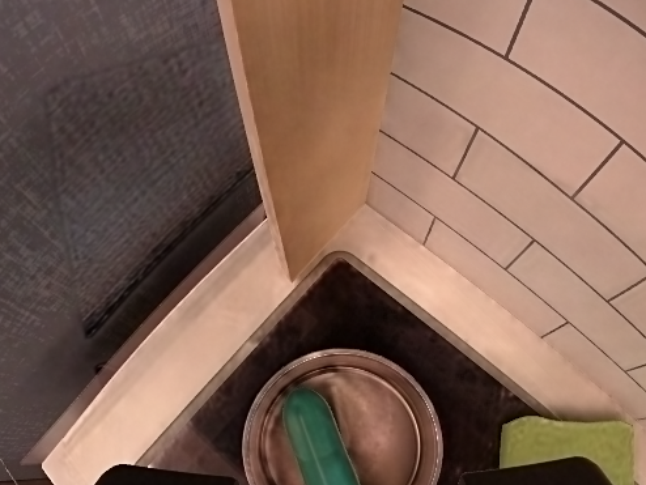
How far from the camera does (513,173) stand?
157mm

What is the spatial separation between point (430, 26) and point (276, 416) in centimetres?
19.9

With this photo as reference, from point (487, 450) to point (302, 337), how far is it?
12.5 centimetres

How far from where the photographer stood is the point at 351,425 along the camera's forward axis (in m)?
0.199

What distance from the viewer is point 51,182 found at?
7.57 inches

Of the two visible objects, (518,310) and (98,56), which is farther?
(518,310)

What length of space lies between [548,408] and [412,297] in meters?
0.113

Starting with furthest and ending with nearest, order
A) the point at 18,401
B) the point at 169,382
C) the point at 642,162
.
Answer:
the point at 18,401
the point at 169,382
the point at 642,162

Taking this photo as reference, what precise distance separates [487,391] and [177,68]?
268 mm

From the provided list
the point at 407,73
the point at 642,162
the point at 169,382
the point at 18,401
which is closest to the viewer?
the point at 642,162

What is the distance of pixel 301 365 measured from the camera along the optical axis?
191mm

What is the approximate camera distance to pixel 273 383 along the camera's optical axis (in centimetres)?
18.6

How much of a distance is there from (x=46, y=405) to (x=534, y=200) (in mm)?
402

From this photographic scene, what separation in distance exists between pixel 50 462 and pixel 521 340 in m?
0.313

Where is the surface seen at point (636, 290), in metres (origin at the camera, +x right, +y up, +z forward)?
(0.141, -0.018, 0.141)

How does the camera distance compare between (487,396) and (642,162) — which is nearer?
(642,162)

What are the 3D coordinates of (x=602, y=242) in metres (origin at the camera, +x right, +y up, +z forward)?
(0.118, 0.003, 0.142)

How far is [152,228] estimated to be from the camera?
0.296 meters

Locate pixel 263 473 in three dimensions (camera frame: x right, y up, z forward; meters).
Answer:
(-0.032, -0.121, 0.185)

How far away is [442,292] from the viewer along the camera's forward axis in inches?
9.41

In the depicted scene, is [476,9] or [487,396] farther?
[487,396]

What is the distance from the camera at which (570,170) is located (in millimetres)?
133

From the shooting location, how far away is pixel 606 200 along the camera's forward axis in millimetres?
128
